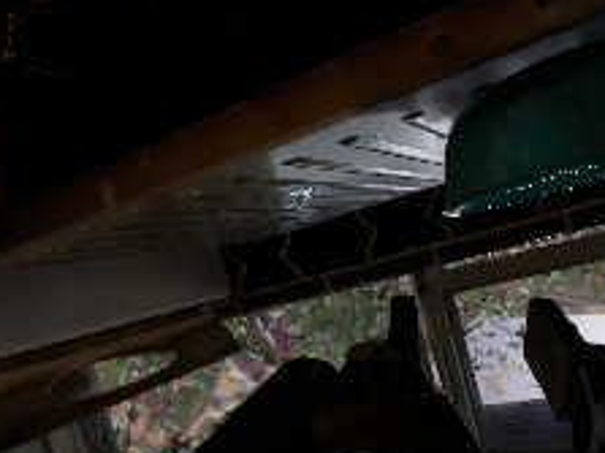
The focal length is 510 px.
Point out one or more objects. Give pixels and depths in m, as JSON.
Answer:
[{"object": "turquoise bowl", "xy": [571, 142], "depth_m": 0.143}]

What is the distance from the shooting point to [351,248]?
0.661 m

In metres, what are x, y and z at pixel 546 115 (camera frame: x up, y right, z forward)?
(0.033, 0.075, 0.150)

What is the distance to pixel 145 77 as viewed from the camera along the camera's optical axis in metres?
0.384

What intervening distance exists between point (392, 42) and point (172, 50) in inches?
11.20

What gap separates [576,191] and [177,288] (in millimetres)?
445

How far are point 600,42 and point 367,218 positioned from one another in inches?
19.28

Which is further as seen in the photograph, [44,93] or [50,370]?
[50,370]

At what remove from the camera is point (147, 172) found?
0.228m

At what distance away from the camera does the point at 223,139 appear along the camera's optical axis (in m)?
0.207

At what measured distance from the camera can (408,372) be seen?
110mm

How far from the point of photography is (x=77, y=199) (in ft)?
0.826

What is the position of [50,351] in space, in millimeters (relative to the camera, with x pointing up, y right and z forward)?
(-115, -219, 489)

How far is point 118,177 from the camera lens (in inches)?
9.35

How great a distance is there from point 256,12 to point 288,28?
43mm

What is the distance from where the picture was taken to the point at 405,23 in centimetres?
49.1
